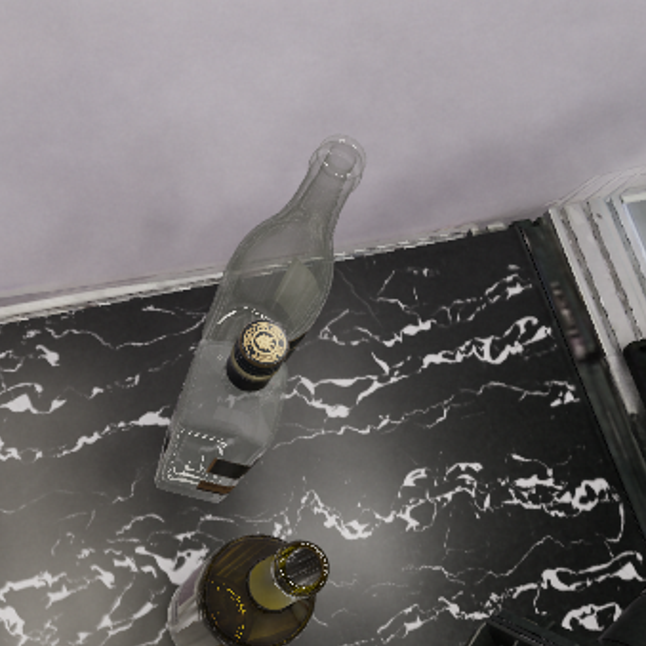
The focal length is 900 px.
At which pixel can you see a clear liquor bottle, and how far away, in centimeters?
[218,403], 56.3 centimeters

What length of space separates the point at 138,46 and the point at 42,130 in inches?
3.74

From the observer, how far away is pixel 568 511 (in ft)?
2.737

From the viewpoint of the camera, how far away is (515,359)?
88.3cm

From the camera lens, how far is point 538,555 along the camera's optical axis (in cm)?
80.8

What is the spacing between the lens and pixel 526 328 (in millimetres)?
900

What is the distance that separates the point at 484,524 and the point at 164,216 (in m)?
0.388

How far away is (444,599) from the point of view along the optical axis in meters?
0.768

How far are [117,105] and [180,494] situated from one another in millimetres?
331

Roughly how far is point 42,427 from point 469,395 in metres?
0.389

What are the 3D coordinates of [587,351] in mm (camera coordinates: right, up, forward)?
(260, -31, 917)

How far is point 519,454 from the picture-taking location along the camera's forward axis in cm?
84.3

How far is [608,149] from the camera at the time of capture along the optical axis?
2.804ft

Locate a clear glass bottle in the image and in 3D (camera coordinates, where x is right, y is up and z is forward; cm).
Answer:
(269,260), at (-3.8, 4.2, 62.9)

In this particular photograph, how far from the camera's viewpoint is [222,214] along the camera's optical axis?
73.0cm

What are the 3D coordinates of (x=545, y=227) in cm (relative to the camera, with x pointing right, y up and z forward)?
(22.7, 9.4, 96.3)
